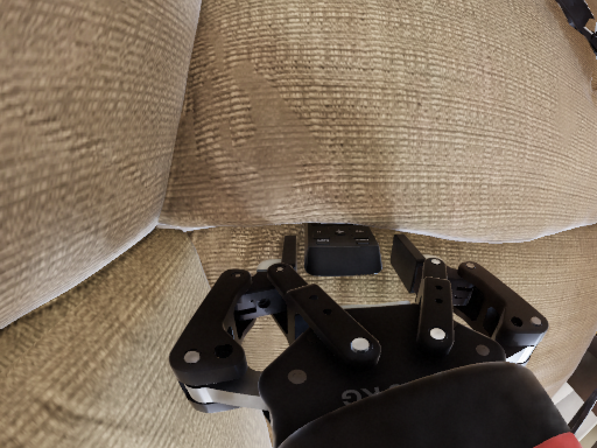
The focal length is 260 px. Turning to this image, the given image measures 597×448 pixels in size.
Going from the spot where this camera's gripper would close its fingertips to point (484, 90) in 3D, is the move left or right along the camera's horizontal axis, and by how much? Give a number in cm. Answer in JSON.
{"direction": "right", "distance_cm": 8.5}

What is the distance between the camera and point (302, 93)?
12.5 cm

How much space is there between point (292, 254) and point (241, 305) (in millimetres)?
38

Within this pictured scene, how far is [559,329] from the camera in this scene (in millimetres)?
199

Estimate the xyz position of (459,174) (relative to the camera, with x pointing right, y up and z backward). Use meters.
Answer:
(0.100, 0.031, -0.139)

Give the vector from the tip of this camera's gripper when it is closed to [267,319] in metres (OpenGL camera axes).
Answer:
(-0.055, -0.064, -0.036)

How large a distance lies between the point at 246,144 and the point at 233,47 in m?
0.059

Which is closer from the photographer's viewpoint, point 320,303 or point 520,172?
point 320,303

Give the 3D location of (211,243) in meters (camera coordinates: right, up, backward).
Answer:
(-0.071, -0.016, -0.207)

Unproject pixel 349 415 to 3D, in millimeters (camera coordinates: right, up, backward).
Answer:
(9, -33, -36)

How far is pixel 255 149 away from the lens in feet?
0.429

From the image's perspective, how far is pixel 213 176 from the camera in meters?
0.132

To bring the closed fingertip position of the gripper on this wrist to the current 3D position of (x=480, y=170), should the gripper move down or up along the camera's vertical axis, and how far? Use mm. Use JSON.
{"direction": "up", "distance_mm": 48}

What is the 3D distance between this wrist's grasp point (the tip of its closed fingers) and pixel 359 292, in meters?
0.056

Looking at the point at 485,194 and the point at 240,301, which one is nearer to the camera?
the point at 240,301

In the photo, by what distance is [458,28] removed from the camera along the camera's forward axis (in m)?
0.108

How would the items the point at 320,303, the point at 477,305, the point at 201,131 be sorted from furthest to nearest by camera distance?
the point at 201,131, the point at 477,305, the point at 320,303

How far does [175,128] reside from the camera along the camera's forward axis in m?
0.124

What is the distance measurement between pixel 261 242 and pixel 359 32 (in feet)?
0.529

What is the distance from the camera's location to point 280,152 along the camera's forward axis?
13.2 centimetres

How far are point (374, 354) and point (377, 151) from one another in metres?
0.104

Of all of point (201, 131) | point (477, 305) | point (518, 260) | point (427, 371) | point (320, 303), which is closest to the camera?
point (427, 371)

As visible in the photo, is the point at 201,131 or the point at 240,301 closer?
the point at 240,301

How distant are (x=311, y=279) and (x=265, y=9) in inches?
7.39

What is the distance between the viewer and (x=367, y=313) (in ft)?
0.295

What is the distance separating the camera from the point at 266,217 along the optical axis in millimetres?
137

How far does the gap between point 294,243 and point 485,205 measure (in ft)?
0.429
